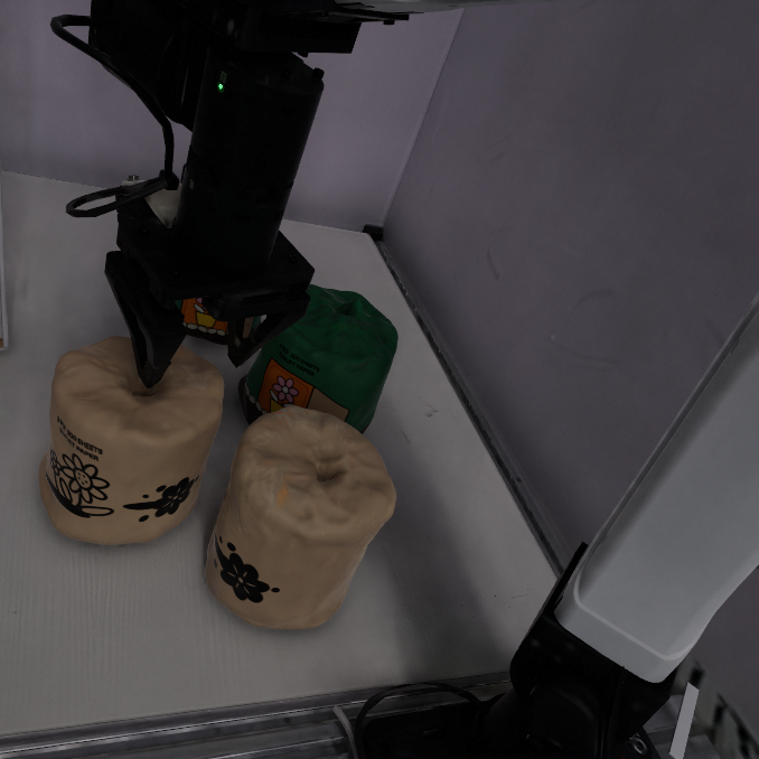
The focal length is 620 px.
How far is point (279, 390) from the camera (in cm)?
52.2
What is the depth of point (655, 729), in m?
0.452
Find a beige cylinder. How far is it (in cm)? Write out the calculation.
Position in the image: (104, 487)
Opposite edges: (50, 430), (209, 455)
Span in the image = √((209 - 50)² + (455 - 430)²) = 161 px
Real span ≈ 10.2 cm
Distance from the camera = focal length · real span / span in the image = 620 · 10.2 / 161 = 39.3 cm
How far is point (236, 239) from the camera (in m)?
0.331
